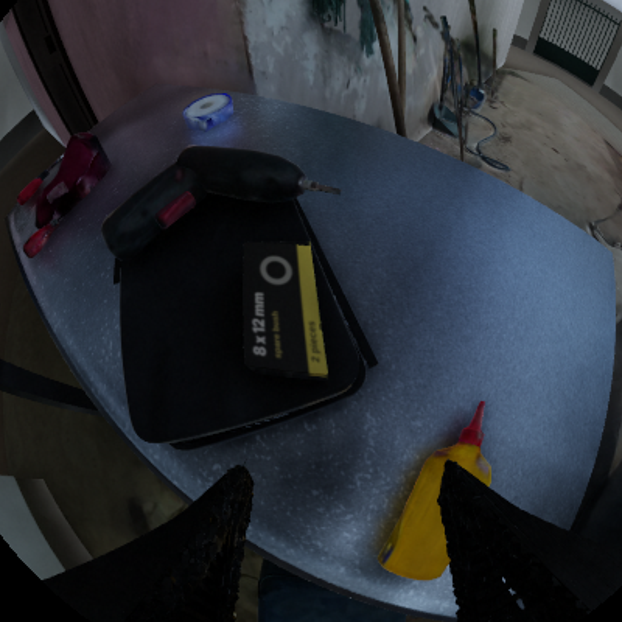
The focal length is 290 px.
From the camera, how far is the small black carton seen at (277, 288)? No need to be exact. Tell me briefly. Answer: The depth is 18 cm.
From the camera, how far is the surface at (454, 520)? No need to be exact. Tell me briefly. Answer: The depth is 7 cm.
From the camera, how far is the tape roll seen at (221, 108)? No need to be exact. Tell me briefly. Answer: The depth is 39 cm.
From the camera, how far is the surface at (125, 241)? No need to be exact. Tell me briefly. Answer: The depth is 20 cm.
From the camera, how far is the maroon pouch seen at (83, 168)? No need to be exact. Tell me briefly. Answer: The depth is 33 cm.
From the camera, how far is the wooden poles seen at (395, 98)? No need to be exact. Tell me briefly. Answer: The depth is 50 cm.
